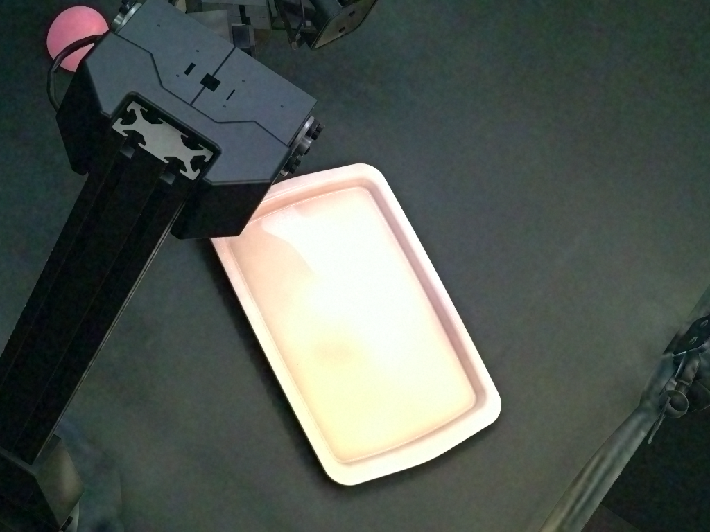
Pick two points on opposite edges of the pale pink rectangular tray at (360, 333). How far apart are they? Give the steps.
Real size ≈ 22.8 cm
Opposite edges: (284, 180), (425, 462)
Size in the image = √((425 − 284)² + (462 − 180)²) = 315 px
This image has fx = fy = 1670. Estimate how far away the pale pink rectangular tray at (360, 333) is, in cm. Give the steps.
Depth = focal length × real size / size in the image = 1670 × 22.8 / 315 = 120.9 cm
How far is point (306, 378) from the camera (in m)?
1.165
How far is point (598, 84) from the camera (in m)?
1.348
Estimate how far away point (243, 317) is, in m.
1.170
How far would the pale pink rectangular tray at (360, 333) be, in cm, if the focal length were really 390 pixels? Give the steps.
Depth = focal length × real size / size in the image = 390 × 22.8 / 315 = 28.2 cm
